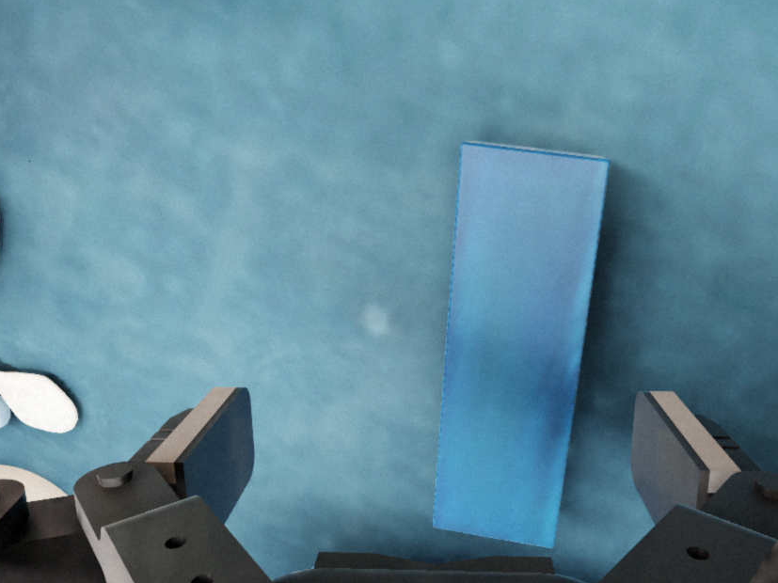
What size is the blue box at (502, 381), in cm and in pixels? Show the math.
True span ~ 15.8 cm
Edge pixels: (480, 535), (536, 147)
Span in pixels = sqrt((536 - 480)**2 + (535 - 147)**2) = 392 px
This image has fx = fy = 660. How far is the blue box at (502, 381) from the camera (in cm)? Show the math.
Distance from the camera = focal length * true span / span in pixels = 660 * 15.8 / 392 = 26.6 cm
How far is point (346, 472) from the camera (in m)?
0.33
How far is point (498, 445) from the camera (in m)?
0.26
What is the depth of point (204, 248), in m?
0.31
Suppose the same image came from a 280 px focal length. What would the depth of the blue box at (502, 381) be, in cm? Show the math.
Distance from the camera = focal length * true span / span in pixels = 280 * 15.8 / 392 = 11.3 cm
